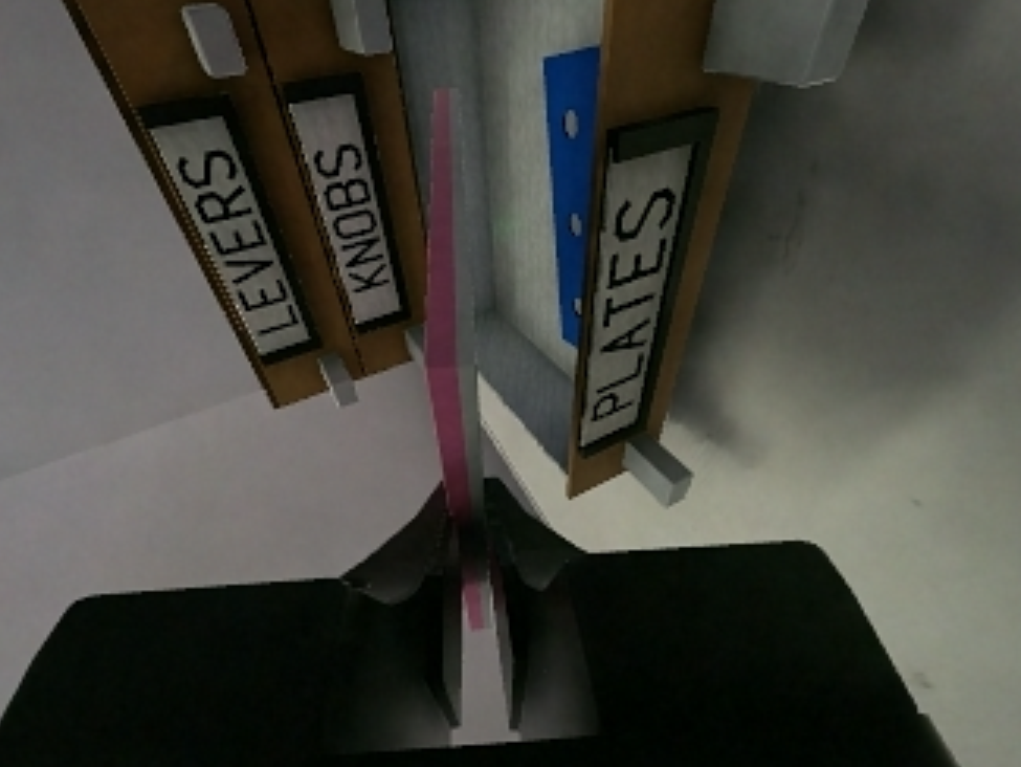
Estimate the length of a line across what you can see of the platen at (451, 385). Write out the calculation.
Real size ≈ 15.8 cm
Opposite edges: (433, 88), (466, 609)
Apparent size = √((466 - 433)² + (609 - 88)²) = 522 px
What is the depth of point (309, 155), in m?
0.24
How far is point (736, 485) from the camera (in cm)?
25.4
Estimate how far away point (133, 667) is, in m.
0.03
